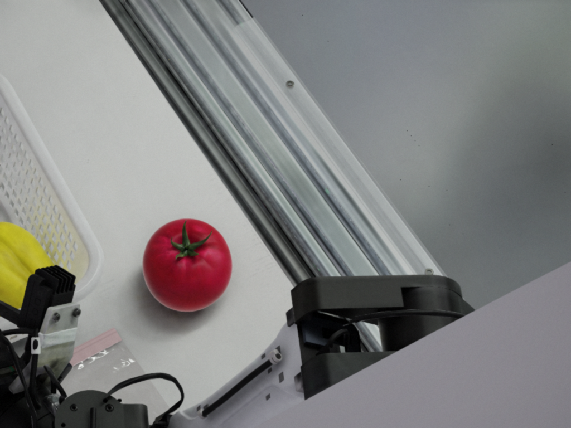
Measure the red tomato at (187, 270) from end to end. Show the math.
True size ≈ 8.3 cm
Opposite edges: (187, 218), (187, 311)
Size in pixels = 311 - 218 = 93 px
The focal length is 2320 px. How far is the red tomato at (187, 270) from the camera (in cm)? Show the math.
Distance = focal length * true size / size in pixels = 2320 * 8.3 / 93 = 207.1 cm
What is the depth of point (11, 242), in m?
2.001
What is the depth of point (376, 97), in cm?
218.1
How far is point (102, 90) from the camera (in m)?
2.186
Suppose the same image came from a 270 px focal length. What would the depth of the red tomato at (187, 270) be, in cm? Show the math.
Distance = focal length * true size / size in pixels = 270 * 8.3 / 93 = 24.1 cm
